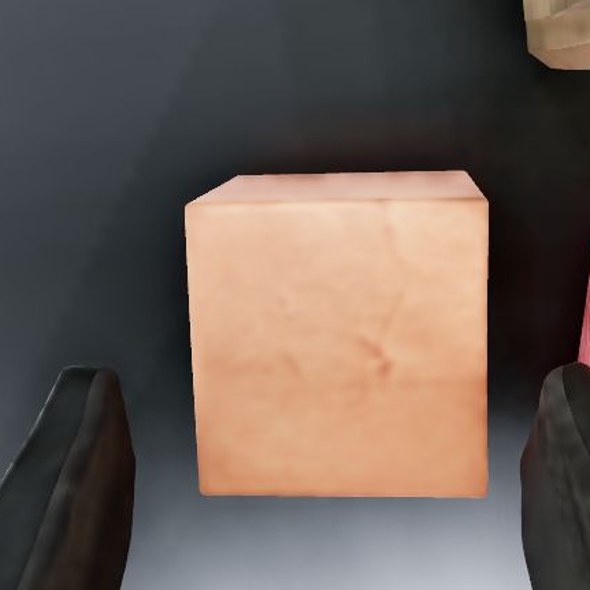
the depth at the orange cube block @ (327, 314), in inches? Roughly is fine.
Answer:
Approx. 4 in
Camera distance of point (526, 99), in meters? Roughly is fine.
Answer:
Approx. 0.14 m
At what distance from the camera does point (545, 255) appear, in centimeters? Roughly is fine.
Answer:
Approx. 14 cm
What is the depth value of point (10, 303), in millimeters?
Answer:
Approx. 151 mm
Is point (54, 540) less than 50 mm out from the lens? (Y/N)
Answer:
N
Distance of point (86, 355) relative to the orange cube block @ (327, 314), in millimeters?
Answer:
Approx. 55 mm
